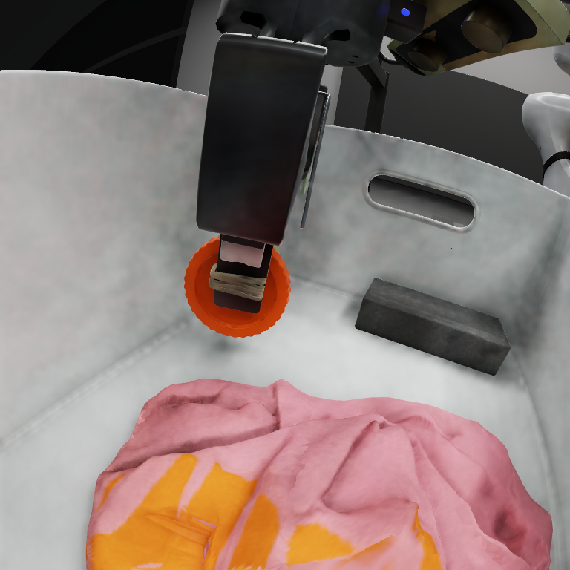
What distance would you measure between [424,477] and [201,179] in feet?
0.411

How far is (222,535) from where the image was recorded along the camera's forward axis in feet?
0.206

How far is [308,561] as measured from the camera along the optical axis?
5.0cm

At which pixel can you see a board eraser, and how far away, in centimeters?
[490, 347], 17.7 centimeters

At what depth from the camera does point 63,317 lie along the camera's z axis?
107 millimetres

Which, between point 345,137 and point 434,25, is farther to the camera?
point 345,137

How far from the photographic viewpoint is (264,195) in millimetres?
75

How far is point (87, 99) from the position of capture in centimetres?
8.6

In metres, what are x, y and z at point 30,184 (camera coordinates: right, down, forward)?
(-0.100, -0.039, 0.077)

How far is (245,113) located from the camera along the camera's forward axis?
0.061 metres

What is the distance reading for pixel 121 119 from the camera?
0.107 m

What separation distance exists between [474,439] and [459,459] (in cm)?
1.7

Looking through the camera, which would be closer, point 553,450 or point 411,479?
point 411,479

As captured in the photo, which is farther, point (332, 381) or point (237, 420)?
point (332, 381)

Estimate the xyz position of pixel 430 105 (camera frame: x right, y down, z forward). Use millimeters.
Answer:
(851, -1050, 1316)

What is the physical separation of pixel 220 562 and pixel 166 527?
0.065ft

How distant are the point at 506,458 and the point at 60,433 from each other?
0.217 metres

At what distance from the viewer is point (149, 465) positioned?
0.072m
